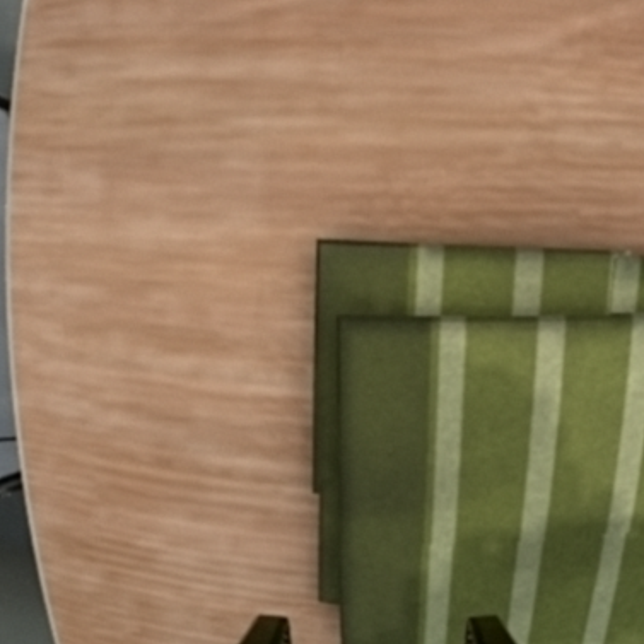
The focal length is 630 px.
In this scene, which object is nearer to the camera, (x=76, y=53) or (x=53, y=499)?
(x=76, y=53)

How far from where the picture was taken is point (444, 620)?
17.8cm

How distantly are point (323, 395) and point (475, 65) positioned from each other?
0.096 meters

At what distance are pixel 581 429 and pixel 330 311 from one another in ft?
0.246

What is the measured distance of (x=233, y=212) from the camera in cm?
16.5

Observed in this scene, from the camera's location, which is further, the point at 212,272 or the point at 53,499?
the point at 53,499

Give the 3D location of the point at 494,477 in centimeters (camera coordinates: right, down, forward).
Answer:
(4.6, 4.4, 16.4)

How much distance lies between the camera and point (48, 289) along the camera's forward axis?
0.585 feet

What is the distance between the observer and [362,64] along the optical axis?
15.2cm

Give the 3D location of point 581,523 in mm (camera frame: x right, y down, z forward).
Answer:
(73, 61, 165)

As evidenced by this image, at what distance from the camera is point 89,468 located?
191 mm

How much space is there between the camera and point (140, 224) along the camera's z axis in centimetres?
17.0

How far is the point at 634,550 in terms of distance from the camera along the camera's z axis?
0.165m

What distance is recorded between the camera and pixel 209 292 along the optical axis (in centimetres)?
17.1

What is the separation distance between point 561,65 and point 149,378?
14.5 cm

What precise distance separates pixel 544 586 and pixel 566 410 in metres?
0.059
